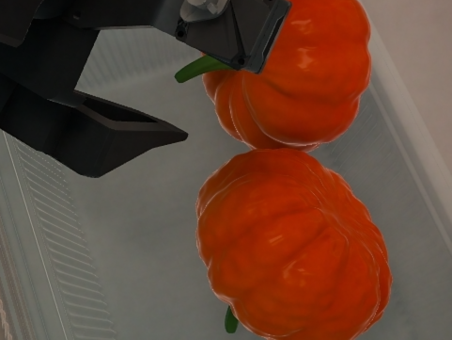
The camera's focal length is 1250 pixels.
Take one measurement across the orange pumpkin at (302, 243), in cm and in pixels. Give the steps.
Physical size ≈ 7.9 cm
Opposite edges: (196, 243), (385, 243)
Size in pixels = 385 − 196 = 189 px
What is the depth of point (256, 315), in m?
0.480
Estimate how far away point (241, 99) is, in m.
0.542
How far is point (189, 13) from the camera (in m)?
0.376
